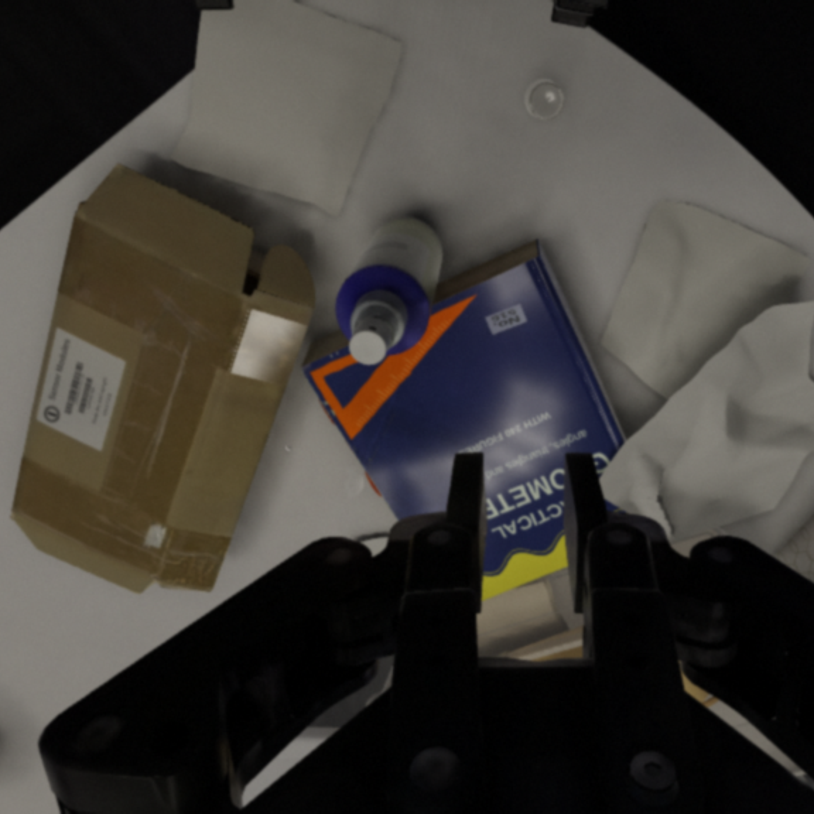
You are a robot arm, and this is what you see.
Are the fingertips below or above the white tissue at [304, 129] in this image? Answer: below
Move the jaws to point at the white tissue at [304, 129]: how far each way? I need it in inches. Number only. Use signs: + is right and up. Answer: [-5.4, 2.9]
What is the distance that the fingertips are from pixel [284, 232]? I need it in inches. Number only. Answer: 15.3
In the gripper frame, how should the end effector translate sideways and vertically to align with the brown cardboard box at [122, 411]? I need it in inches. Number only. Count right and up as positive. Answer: [-10.5, -4.2]
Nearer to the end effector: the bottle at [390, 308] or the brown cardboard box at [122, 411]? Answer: bottle
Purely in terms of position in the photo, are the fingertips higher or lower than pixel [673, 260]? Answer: lower
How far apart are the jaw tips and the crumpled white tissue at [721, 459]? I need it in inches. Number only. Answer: 16.5
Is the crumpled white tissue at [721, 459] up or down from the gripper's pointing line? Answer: down
